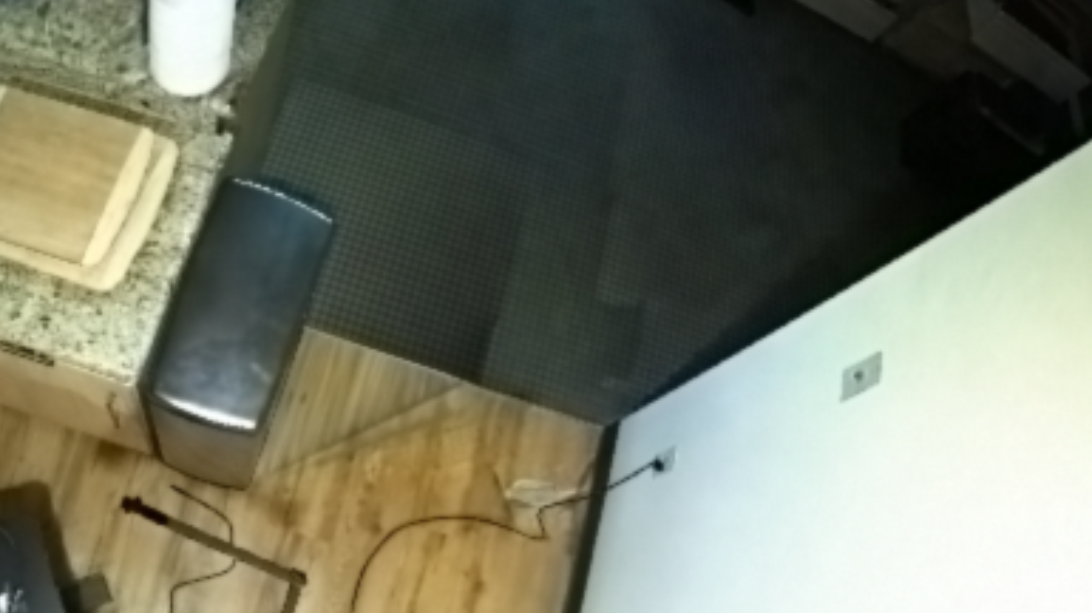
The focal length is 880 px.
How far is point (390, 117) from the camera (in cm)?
261.0
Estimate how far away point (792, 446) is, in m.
1.57
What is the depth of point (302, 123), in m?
2.51
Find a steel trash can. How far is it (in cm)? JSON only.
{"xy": [239, 259], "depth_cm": 166.1}
